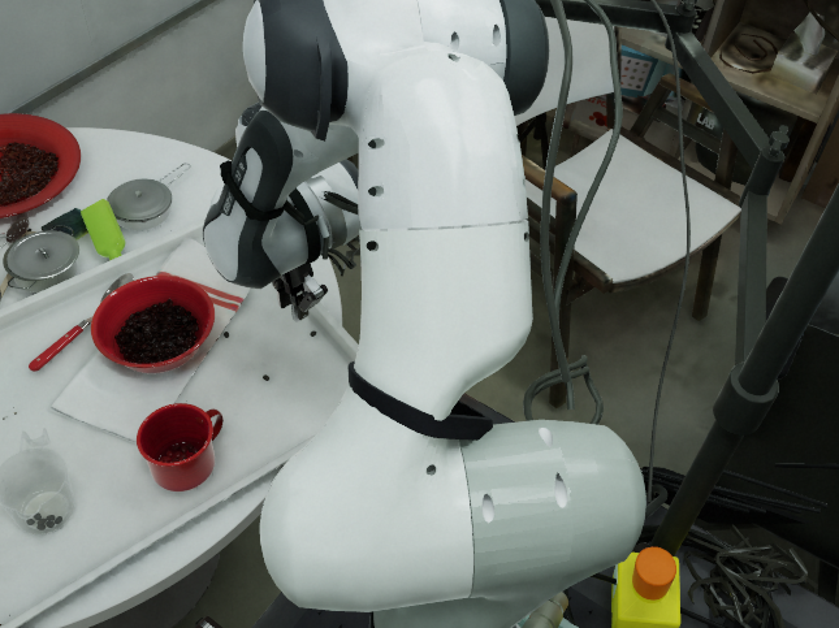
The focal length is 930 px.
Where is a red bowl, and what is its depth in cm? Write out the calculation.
Position in the image: (117, 311)
Opposite edges: (91, 324), (213, 324)
Apparent span = 213 - 91 = 122 px
Physical span ~ 16.3 cm
Depth = focal length * physical span / apparent span = 930 * 16.3 / 122 = 124.3 cm
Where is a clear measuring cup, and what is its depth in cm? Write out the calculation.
Position in the image: (29, 489)
Opposite edges: (14, 453), (58, 528)
Apparent span = sqrt((58 - 14)**2 + (528 - 453)**2) = 87 px
Physical span ~ 10.5 cm
Depth = focal length * physical span / apparent span = 930 * 10.5 / 87 = 112.2 cm
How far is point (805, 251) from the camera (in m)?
0.65
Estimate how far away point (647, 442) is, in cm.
218.5
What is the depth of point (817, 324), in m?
1.92
